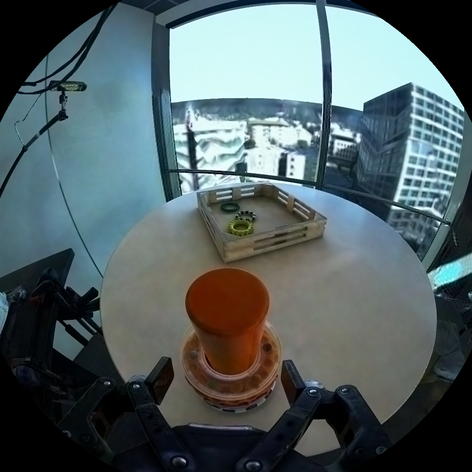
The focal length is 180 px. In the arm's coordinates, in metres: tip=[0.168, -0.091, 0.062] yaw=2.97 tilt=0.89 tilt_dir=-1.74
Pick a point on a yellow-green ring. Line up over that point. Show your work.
Yellow-green ring: pixel (236, 232)
Spot straight below the gripper: (230, 378)
Gap right in the picture ≈ 0.008 m
Gap up in the picture ≈ 0.332 m
Picture right, in the arm's axes = (cos(yaw), sin(yaw)) = (cos(2.97), sin(2.97)) = (-0.985, 0.171)
Picture up, in the arm's axes = (-sin(yaw), cos(yaw)) = (-0.171, -0.985)
Move = gap right · picture right + gap up · picture up = 0.008 · (-0.985, 0.171) + 0.332 · (-0.171, -0.985) = (-0.065, -0.326) m
Target = tip + move = (0.168, -0.091) + (-0.065, -0.326) = (0.103, -0.417) m
Length of the move = √((-0.065)² + (-0.326)²) = 0.332 m
Lined up before moving (within 0.02 m)? 0.332 ≥ 0.02, so no
